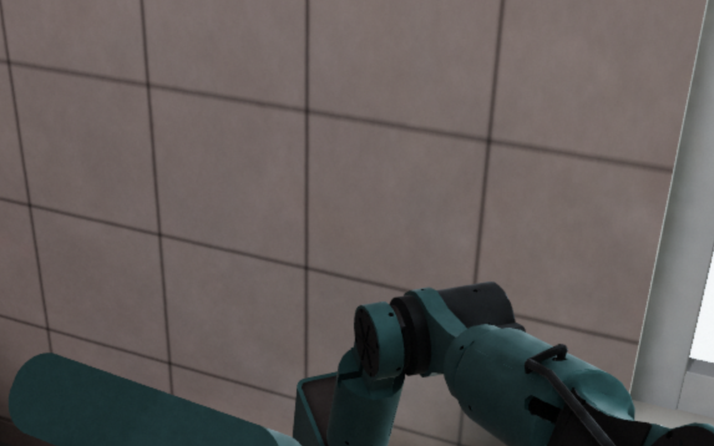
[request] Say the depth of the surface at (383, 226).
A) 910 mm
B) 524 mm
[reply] A
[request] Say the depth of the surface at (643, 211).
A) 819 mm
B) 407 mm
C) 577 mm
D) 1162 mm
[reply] A
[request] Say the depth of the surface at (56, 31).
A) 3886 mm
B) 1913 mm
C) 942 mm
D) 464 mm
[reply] C
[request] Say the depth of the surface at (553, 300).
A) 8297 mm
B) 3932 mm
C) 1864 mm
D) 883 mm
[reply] D
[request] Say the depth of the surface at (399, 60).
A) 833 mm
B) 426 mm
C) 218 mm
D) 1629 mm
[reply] A
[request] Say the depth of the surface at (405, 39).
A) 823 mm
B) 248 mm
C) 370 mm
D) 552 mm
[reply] A
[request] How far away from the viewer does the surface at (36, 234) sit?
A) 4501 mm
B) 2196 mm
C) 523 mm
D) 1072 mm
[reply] D
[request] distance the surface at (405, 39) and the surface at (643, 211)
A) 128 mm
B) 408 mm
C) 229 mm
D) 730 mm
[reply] C
